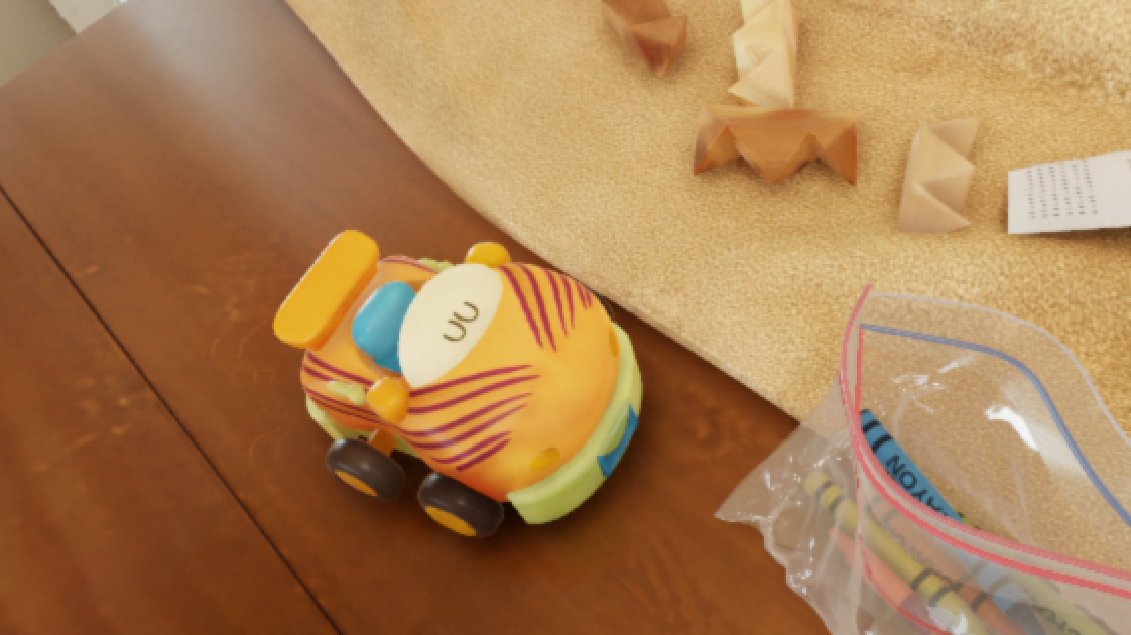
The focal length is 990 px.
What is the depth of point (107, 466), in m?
0.412
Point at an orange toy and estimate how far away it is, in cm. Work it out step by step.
Pixel: (478, 345)
Opposite edges: (284, 301), (620, 458)
Size in pixels = √((620 - 284)² + (458 - 301)²) = 371 px
Actual size ≈ 12.7 cm
Depth = focal length × actual size / size in pixels = 990 × 12.7 / 371 = 33.9 cm
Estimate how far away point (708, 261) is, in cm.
37.9
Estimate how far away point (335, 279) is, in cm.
34.5
